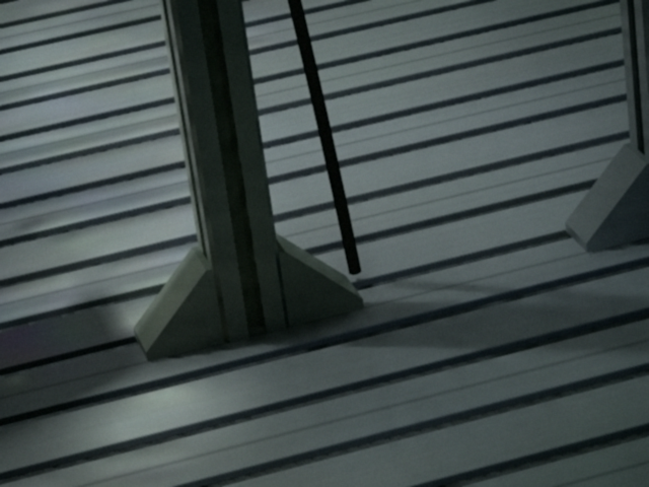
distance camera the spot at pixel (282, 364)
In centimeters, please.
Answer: I'd say 103.5 centimetres.
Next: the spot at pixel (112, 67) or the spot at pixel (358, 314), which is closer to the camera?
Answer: Should be the spot at pixel (358, 314).
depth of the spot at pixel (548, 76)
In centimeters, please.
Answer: I'd say 129.2 centimetres.
